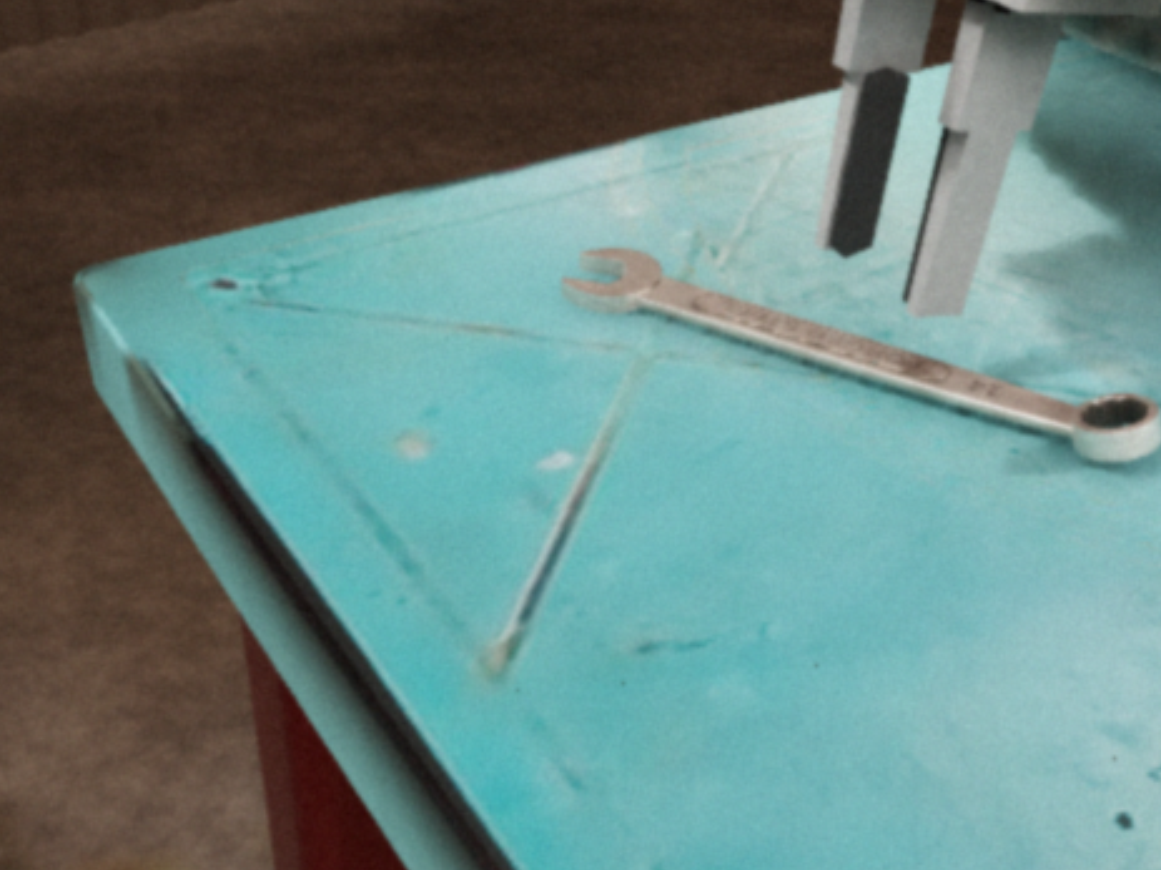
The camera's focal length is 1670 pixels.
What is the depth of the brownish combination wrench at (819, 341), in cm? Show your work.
Physical span ≈ 15.8 cm
Edge pixels: (612, 282), (1160, 440)
Apparent span = √((1160 − 612)² + (440 − 282)²) = 570 px
Depth = focal length × physical span / apparent span = 1670 × 15.8 / 570 = 46.3 cm
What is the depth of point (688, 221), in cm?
52.8
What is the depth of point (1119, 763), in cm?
33.2
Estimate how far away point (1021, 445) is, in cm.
42.4
